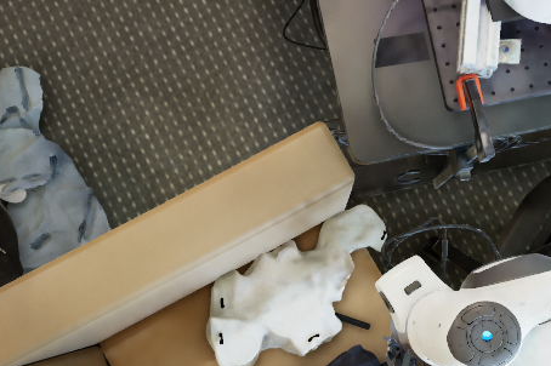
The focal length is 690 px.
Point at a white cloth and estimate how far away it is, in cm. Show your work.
Position in the image: (250, 307)
Opposite edges: (276, 247), (326, 341)
Apparent size = sqrt((326 - 276)^2 + (341 - 247)^2) = 106 px
Actual size: about 17.9 cm
Depth = focal length * actual size / apparent size = 690 * 17.9 / 106 = 116.5 cm
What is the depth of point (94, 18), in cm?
165.5
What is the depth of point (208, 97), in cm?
163.0
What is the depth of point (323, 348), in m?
1.164
